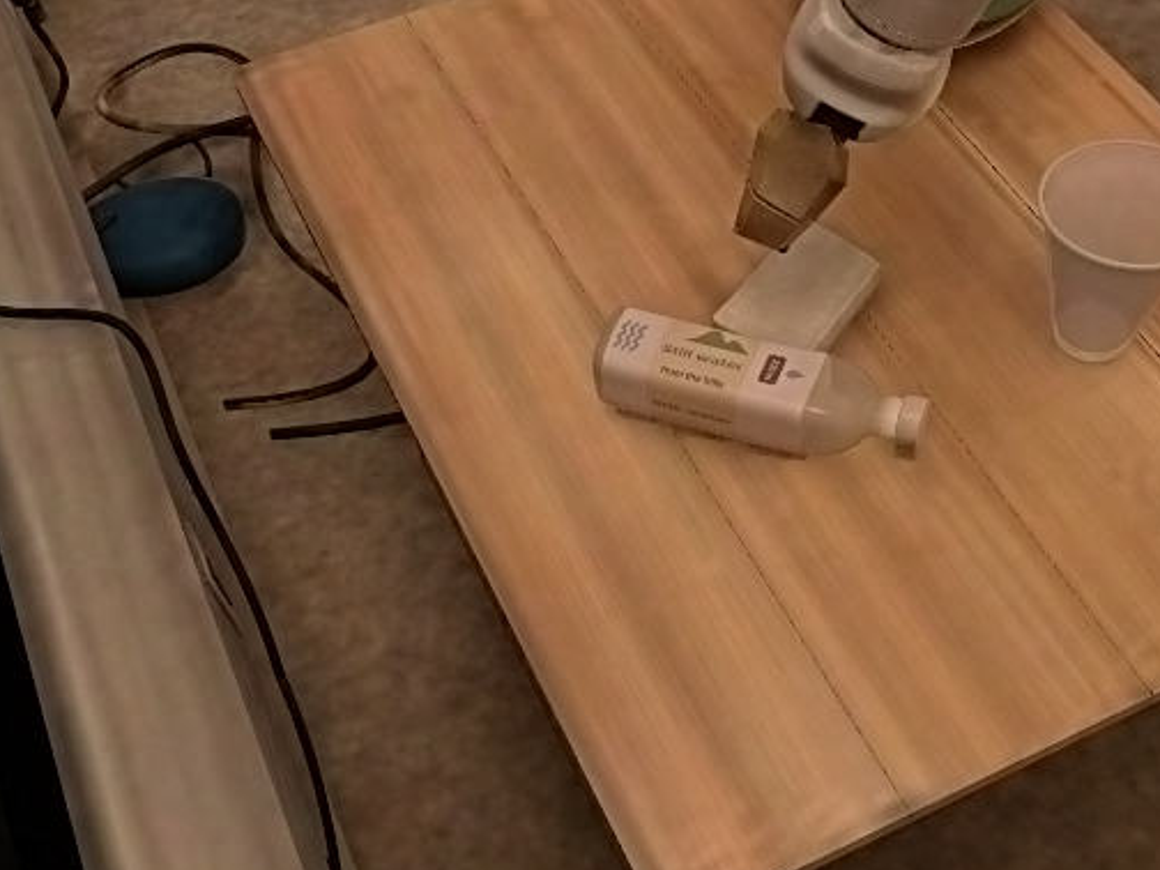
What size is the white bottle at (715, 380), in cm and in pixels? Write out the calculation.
True span ≈ 19.4 cm
Endpoints: (594, 352), (896, 423)
Span in pixels = sqrt((896 - 594)^2 + (423 - 352)^2) = 310 px
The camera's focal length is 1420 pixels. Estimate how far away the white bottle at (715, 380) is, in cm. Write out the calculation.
Depth = focal length * true span / span in pixels = 1420 * 19.4 / 310 = 88.9 cm
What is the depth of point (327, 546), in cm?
143.0
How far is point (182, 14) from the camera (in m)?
1.94
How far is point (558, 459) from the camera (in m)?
0.91
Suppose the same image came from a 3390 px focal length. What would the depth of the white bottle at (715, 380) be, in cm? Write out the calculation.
Depth = focal length * true span / span in pixels = 3390 * 19.4 / 310 = 212.1 cm
